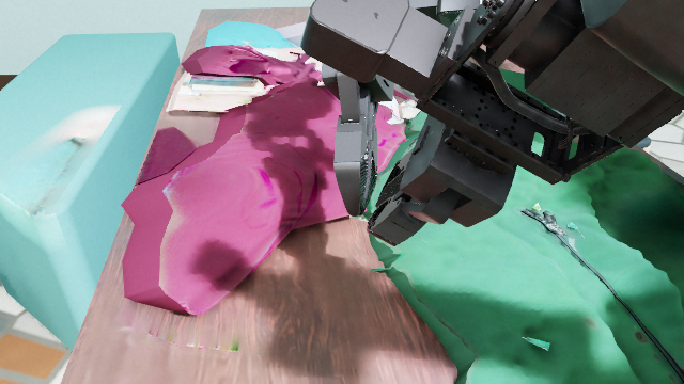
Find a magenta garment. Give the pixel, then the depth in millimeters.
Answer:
(190, 230), 572 millimeters

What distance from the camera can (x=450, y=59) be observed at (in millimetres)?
236

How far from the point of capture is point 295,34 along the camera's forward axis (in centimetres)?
130.9

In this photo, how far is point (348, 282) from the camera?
0.558 m

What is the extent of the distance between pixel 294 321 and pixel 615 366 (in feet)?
1.010

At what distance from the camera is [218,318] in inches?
20.06

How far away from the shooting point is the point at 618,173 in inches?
28.65

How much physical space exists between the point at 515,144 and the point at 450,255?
0.988ft

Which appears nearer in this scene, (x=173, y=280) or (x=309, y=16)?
(x=309, y=16)

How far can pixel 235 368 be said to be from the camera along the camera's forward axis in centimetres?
45.7

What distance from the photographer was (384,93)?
0.489 meters

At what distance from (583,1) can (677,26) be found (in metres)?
0.038

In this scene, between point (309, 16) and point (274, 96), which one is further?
point (274, 96)

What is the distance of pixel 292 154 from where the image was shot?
710 millimetres

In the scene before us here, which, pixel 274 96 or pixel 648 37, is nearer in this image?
pixel 648 37

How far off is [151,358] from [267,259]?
0.175m

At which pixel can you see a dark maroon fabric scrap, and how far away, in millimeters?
(161, 157), 803 millimeters

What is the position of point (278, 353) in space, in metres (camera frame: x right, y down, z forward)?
(-0.062, 0.158, 0.472)

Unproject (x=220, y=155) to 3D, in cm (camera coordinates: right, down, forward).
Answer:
(-17.7, -5.4, 70.3)
